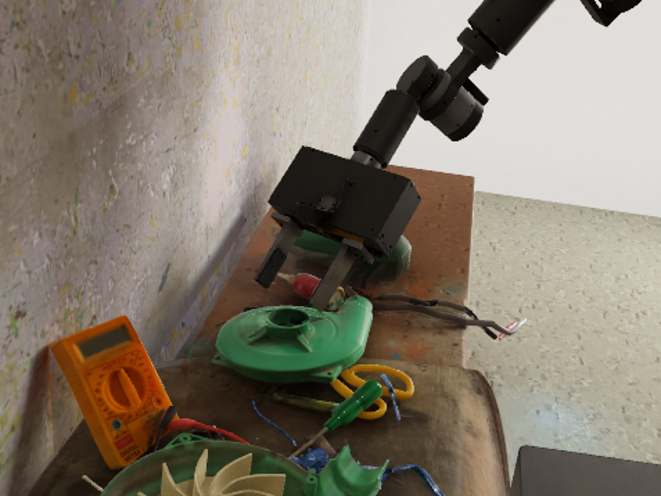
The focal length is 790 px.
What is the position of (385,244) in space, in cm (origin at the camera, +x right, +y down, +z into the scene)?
(6.3, -0.4, 87.4)

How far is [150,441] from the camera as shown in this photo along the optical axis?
743 mm

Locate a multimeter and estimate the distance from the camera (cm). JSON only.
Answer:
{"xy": [115, 402], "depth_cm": 73.3}

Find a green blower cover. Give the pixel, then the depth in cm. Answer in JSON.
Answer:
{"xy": [306, 341], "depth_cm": 87.4}

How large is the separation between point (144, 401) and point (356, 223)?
0.941ft

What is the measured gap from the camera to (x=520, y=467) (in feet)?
3.073

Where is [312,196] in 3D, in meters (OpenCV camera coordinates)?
(-0.018, -0.059, 0.917)

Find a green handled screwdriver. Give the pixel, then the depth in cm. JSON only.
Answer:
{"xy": [359, 398], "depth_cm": 79.8}

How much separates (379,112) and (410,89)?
1.96 inches

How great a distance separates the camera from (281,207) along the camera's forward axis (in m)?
0.930

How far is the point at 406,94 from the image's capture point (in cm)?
93.6

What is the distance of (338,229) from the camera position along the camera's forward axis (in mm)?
893

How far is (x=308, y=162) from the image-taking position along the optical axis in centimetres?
94.3

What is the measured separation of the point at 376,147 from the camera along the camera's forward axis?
0.918 m

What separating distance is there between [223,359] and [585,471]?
0.458 meters

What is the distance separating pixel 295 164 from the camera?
95.0 cm
